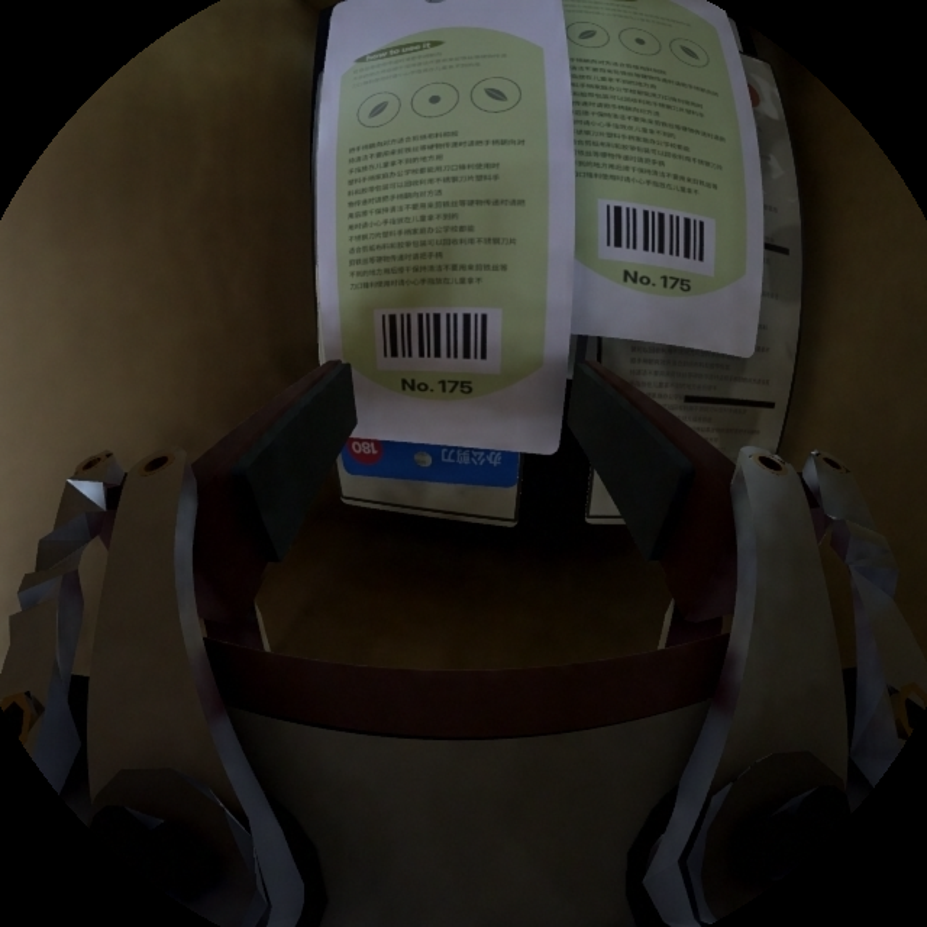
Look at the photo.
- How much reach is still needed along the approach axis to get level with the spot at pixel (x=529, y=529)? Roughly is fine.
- 3 cm
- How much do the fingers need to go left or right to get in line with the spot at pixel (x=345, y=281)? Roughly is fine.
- left 4 cm
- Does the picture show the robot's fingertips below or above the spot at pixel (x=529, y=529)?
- above
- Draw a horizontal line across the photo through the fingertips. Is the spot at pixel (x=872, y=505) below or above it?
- below
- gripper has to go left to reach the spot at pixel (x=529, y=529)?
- no
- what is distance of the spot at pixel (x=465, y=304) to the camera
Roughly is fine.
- 10 cm
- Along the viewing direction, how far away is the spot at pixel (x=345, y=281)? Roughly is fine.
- 10 cm
